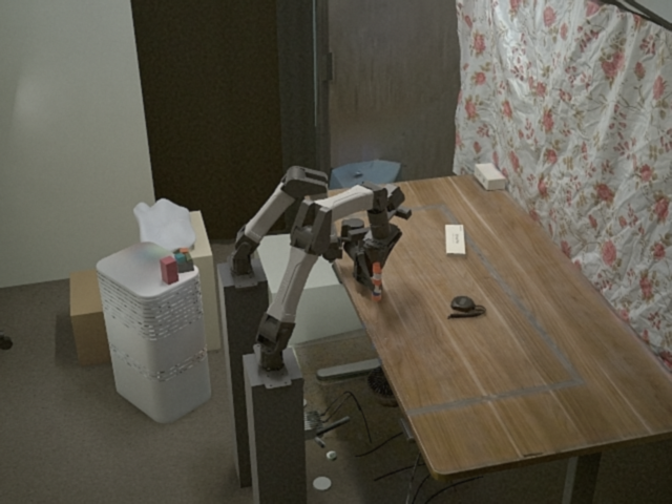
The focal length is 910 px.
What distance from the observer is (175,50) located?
13.760 feet

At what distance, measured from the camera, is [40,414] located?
11.886 feet

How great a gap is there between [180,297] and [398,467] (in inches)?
40.25

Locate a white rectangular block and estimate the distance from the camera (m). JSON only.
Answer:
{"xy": [490, 176], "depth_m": 3.358}

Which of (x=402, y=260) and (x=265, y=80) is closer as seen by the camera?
(x=402, y=260)

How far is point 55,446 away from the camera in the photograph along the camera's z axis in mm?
3462

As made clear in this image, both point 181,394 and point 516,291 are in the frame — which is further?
point 181,394

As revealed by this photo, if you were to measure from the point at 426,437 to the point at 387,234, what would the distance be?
2.114ft

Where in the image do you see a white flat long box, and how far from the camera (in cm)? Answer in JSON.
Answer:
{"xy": [456, 233], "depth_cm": 306.1}

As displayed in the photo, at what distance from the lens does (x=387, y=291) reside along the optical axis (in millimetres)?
2791

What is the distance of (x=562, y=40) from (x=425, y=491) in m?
1.62

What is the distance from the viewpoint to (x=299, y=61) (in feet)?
14.06

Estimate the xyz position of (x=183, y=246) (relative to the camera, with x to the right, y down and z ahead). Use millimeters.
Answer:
(-628, -24, 3734)

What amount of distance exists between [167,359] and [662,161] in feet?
6.35

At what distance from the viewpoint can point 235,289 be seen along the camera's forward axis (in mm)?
2839

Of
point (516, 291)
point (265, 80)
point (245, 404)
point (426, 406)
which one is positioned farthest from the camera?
point (265, 80)

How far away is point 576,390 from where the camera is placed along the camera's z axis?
2381 mm

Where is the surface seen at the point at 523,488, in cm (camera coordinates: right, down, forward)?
(67.2, 84.9, 325.7)

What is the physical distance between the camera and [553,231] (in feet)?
9.90

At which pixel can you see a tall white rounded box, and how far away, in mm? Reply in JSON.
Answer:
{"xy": [129, 288], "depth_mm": 3311}
